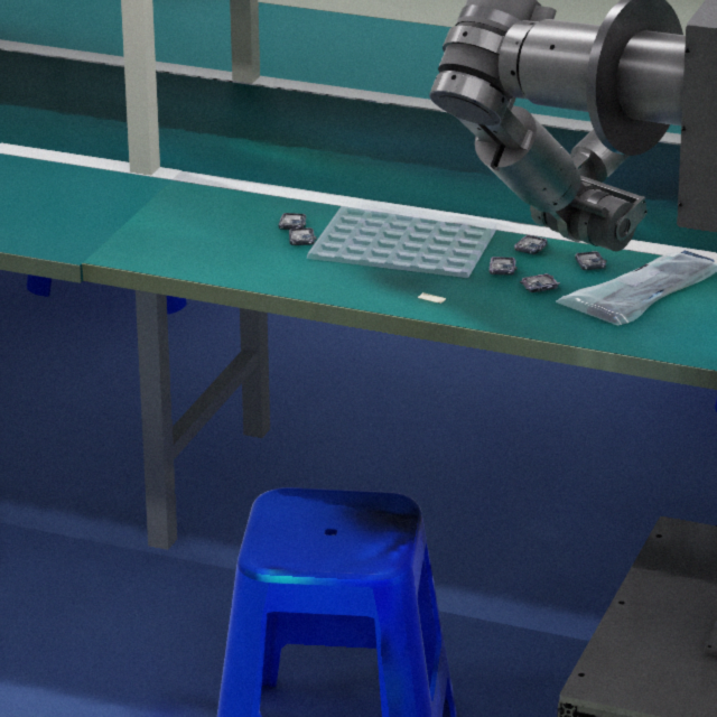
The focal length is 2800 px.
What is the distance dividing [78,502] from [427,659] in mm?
911

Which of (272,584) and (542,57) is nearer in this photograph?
(542,57)

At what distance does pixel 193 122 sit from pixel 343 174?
1.152 ft

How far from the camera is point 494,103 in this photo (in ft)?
12.740

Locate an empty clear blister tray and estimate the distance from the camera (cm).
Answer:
(371,241), 448.8 cm

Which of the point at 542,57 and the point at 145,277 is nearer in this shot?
the point at 542,57

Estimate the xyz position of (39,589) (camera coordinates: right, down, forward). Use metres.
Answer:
(-0.565, 0.410, 4.972)

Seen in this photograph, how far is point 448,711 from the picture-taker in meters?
4.630

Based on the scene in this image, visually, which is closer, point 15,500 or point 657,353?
point 657,353

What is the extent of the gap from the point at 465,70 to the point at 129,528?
61.28 inches

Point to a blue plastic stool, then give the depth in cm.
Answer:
[332, 598], 422.4 cm

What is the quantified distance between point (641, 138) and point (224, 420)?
187.5 centimetres

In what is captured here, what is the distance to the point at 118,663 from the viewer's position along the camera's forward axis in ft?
15.628

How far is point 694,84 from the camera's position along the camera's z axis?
3.648m

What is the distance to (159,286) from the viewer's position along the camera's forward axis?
441.0cm

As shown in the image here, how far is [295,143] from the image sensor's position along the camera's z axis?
15.968 feet

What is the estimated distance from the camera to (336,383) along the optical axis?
5.647 metres

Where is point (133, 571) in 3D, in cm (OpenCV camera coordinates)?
(-40.2, 38.2, 502.3)

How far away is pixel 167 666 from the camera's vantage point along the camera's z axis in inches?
187.25
